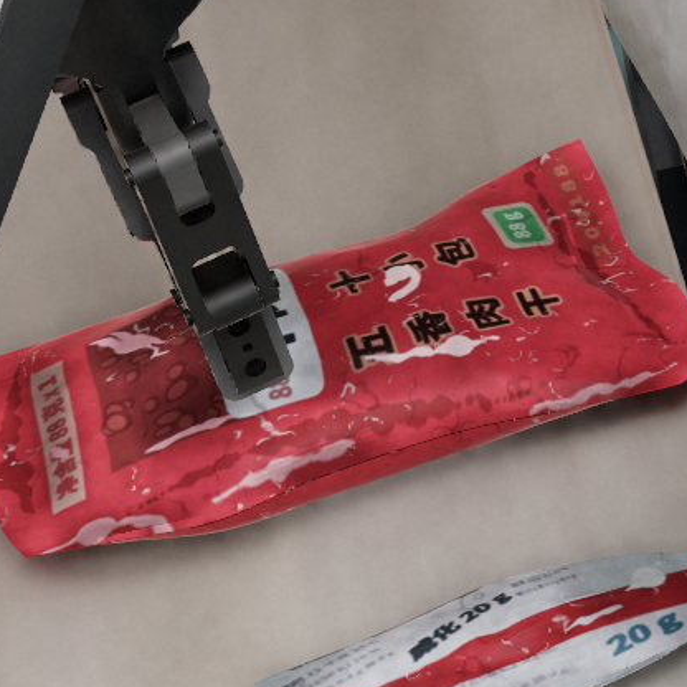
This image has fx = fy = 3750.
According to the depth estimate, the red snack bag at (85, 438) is 4 ft from the camera.
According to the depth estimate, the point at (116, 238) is 4 ft from the camera.
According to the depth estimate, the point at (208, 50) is 5 ft from the camera.
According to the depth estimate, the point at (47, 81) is 2 ft from the camera.
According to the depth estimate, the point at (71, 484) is 4 ft from the camera.
